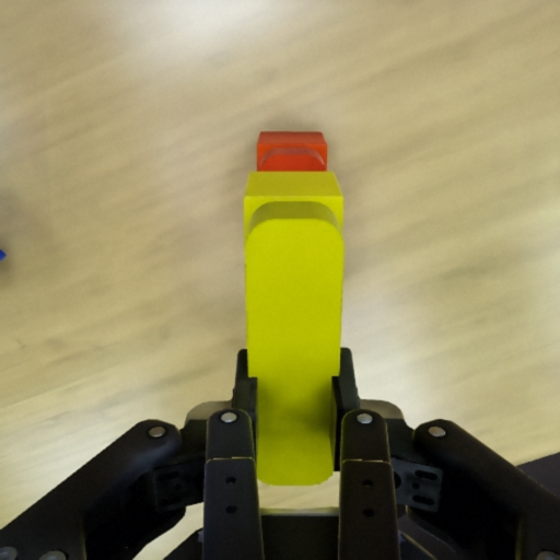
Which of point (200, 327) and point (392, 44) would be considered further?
point (200, 327)

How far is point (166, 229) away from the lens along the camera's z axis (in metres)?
0.327

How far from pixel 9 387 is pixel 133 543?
0.238m

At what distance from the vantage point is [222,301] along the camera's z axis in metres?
0.342

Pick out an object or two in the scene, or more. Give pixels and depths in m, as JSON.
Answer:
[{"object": "yellow block", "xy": [283, 228], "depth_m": 0.174}]

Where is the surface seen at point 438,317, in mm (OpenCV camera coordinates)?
(87, 21, 345)

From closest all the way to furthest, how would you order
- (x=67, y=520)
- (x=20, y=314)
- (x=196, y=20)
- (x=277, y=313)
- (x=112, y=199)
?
1. (x=67, y=520)
2. (x=277, y=313)
3. (x=196, y=20)
4. (x=112, y=199)
5. (x=20, y=314)

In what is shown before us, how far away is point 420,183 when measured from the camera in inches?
12.51

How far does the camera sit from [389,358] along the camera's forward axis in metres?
0.354

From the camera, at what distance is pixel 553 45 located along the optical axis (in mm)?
294

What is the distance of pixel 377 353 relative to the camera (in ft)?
1.158

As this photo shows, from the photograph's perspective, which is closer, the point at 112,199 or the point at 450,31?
the point at 450,31

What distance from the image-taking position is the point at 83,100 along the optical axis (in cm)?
30.4

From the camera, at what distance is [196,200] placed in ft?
1.055

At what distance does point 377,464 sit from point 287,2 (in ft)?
0.735

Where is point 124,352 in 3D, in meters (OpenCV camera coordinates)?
(-0.088, 0.041, 0.353)

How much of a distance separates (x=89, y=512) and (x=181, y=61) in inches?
8.76

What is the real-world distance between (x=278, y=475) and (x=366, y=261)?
6.10 inches
